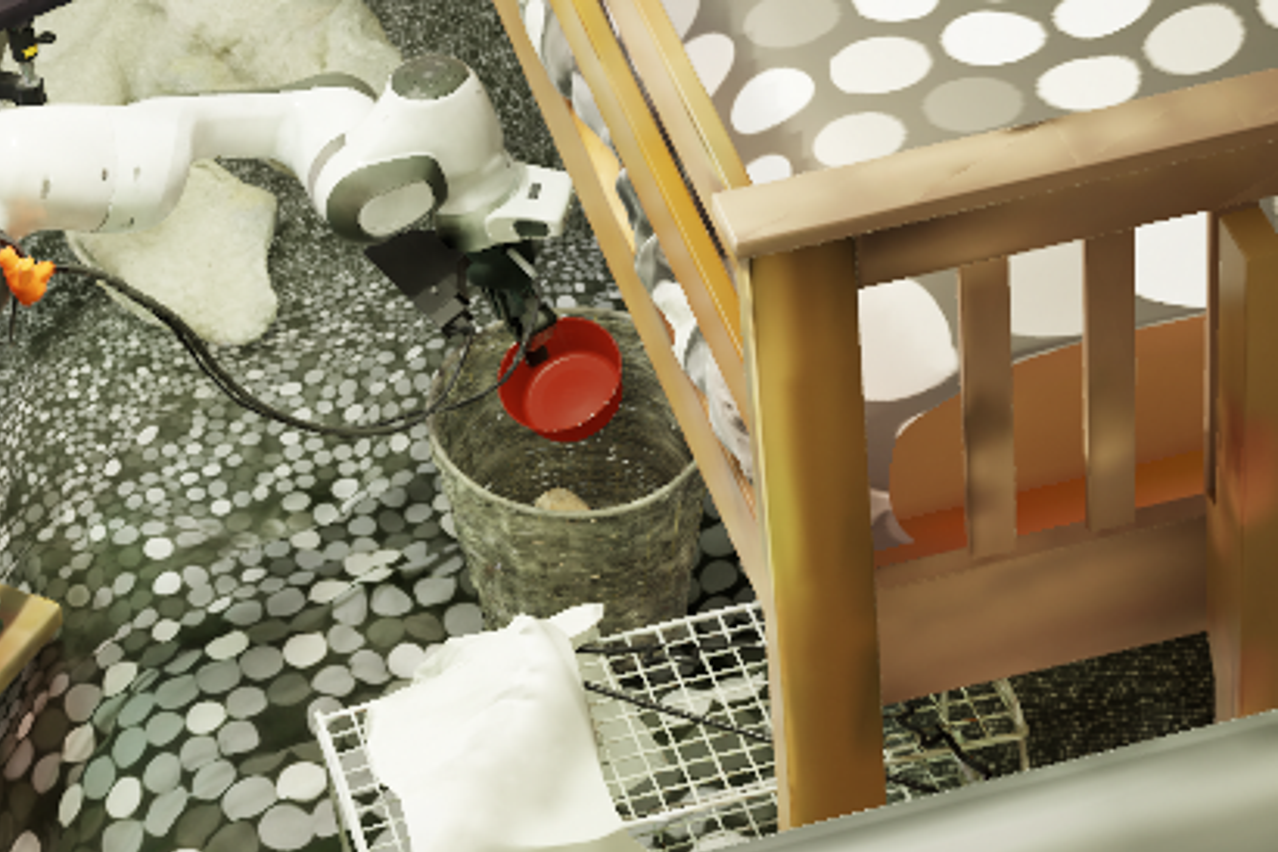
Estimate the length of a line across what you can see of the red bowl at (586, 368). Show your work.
True size ≈ 11.5 cm
Edges: (531, 430), (612, 336)
Apparent size = √((612 − 531)² + (430 − 336)²) = 124 px
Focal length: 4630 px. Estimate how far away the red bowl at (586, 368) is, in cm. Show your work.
Distance from the camera = focal length × true size / apparent size = 4630 × 11.5 / 124 = 429.4 cm
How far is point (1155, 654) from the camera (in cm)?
412.5
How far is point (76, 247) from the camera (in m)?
4.95
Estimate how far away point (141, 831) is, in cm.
436.7
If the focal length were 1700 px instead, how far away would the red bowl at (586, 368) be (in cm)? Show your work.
Distance from the camera = focal length × true size / apparent size = 1700 × 11.5 / 124 = 157.7 cm
